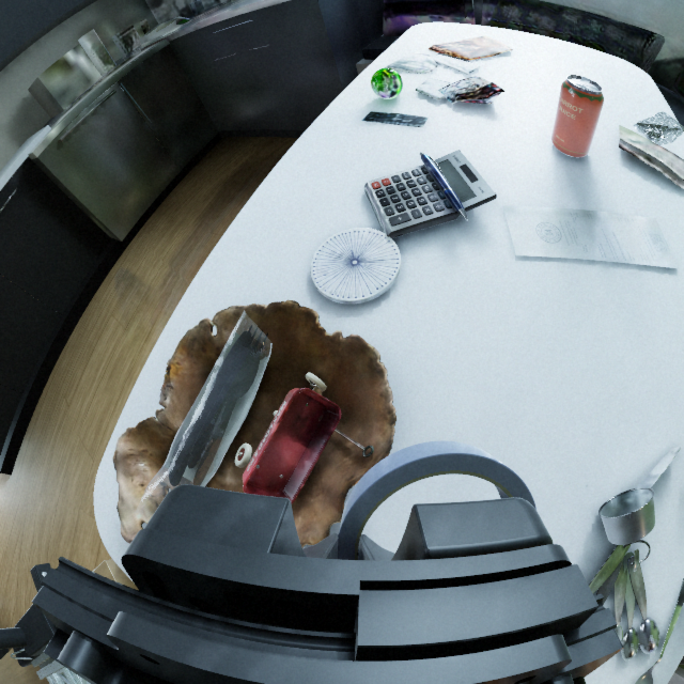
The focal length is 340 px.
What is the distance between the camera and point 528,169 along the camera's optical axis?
38.7 centimetres

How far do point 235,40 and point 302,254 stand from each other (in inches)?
64.95

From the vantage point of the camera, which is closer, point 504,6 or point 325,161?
point 325,161

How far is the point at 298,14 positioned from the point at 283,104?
572mm

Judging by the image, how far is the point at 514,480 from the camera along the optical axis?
12.7 cm

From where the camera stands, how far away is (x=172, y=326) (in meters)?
0.409

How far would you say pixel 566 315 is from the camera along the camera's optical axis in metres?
0.298

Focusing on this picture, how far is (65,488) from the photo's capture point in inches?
46.79

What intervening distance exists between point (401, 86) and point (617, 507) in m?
0.697

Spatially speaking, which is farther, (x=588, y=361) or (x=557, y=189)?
(x=557, y=189)

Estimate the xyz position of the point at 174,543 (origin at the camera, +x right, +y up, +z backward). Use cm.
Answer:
(-2.1, -2.5, -3.4)

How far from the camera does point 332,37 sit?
40.91 inches

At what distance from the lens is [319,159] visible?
48.0cm

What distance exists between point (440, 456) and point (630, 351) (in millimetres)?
295

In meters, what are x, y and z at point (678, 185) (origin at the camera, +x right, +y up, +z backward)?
(0.545, 0.254, -0.311)

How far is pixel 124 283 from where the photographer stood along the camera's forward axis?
1.620 metres

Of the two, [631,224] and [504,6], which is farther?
[504,6]
